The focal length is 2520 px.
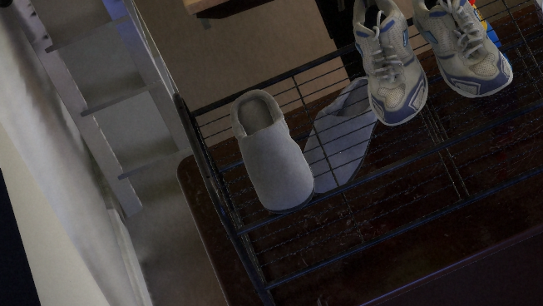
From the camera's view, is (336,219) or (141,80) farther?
(141,80)

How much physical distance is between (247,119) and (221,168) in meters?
0.240

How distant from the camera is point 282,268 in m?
4.658

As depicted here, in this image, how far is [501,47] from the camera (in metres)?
4.634

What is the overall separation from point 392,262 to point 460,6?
527 mm

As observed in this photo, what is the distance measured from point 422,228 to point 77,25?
108.8 centimetres

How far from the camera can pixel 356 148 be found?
453.9cm

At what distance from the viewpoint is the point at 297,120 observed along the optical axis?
15.919ft

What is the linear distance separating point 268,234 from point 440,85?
0.444 m

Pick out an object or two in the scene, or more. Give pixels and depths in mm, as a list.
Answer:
- black metal shoe rack (259, 277): 4435 mm
- grey slide (264, 143): 4318 mm
- grey blue sneaker (393, 74): 4360 mm

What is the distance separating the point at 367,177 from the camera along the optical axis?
4.323 metres

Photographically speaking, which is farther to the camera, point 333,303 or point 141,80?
point 141,80

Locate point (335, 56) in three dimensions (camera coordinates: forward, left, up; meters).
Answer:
(4.505, -0.115, 0.173)

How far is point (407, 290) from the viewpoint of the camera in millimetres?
4573

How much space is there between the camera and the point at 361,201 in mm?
4699

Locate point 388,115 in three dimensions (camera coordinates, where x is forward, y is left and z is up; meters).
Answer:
(4.338, -0.202, 0.065)

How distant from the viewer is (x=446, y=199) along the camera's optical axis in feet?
15.261
